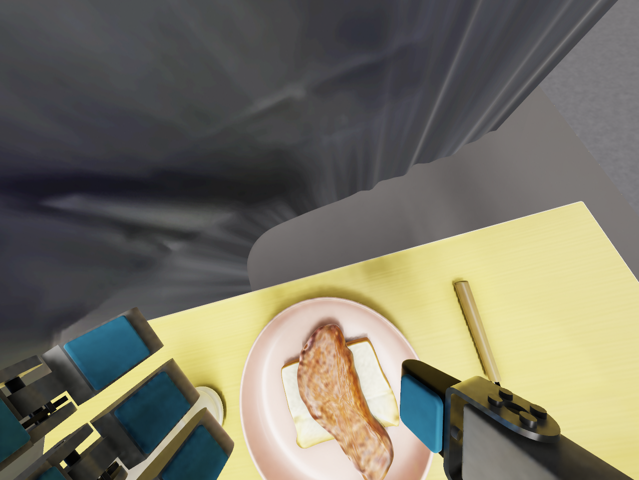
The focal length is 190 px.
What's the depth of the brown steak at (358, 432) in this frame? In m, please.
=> 0.193 metres
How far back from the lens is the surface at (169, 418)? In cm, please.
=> 8.5 centimetres
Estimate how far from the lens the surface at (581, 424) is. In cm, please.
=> 18.9 centimetres
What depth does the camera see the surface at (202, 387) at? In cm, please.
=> 25.1 centimetres
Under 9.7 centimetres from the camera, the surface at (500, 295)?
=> no
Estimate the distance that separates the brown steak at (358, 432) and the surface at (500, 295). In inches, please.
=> 8.6 inches
